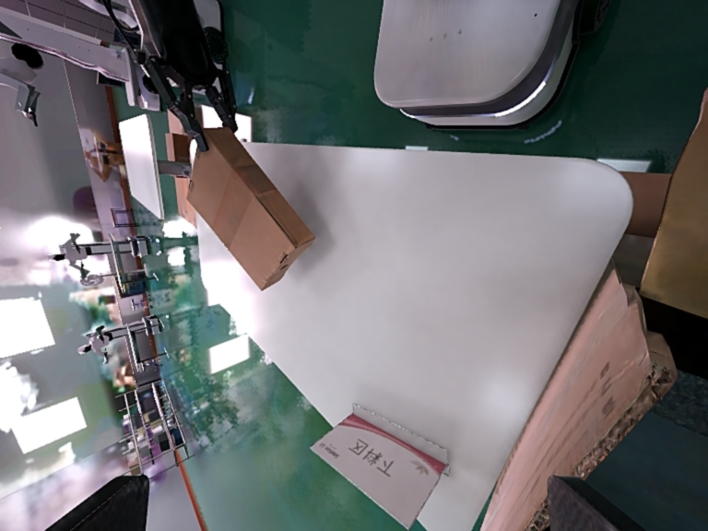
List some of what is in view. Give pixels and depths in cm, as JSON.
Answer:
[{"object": "sign holder", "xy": [397, 459], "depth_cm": 39.2}, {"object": "small cardboard box", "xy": [218, 187], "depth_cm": 43.8}]

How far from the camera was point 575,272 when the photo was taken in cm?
24.0

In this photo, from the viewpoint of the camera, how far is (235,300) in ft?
2.892

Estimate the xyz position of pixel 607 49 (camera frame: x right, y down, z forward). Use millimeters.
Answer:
(623, -532, 615)

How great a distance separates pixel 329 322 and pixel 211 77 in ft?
1.550

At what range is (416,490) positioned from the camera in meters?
0.340

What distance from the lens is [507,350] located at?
29.4cm

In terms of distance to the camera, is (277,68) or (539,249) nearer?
(539,249)

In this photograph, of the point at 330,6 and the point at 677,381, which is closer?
the point at 677,381

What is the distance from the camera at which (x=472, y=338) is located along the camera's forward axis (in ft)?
1.052

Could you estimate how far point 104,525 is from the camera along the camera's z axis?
0.048 m

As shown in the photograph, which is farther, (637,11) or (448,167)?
(637,11)

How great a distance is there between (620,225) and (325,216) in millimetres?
390

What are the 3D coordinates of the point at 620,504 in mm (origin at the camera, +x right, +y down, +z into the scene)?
(294, 264, 275)

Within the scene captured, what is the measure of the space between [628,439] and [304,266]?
52.4 cm

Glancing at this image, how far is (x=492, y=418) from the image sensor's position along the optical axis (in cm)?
32.0

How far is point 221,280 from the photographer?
948mm

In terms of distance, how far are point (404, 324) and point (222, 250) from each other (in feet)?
2.464
